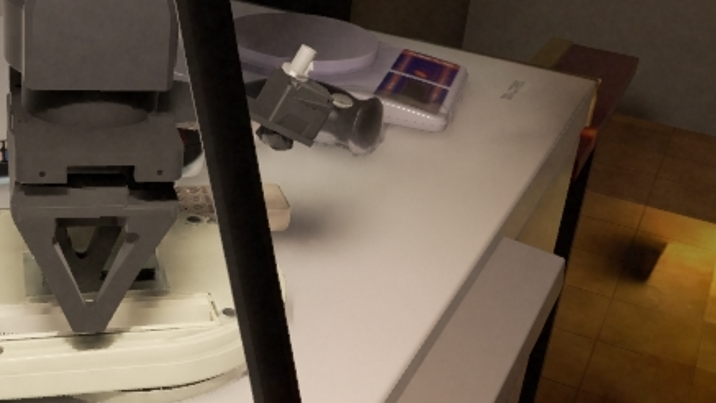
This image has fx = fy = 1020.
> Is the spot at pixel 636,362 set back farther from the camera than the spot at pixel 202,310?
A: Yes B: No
A
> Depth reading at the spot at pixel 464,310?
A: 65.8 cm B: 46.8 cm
A
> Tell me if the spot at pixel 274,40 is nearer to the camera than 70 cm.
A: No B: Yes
A
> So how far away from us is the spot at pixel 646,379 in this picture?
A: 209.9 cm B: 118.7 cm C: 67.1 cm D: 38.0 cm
A
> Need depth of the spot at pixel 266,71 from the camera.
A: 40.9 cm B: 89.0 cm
B
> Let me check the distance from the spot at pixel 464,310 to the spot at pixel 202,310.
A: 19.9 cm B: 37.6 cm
A
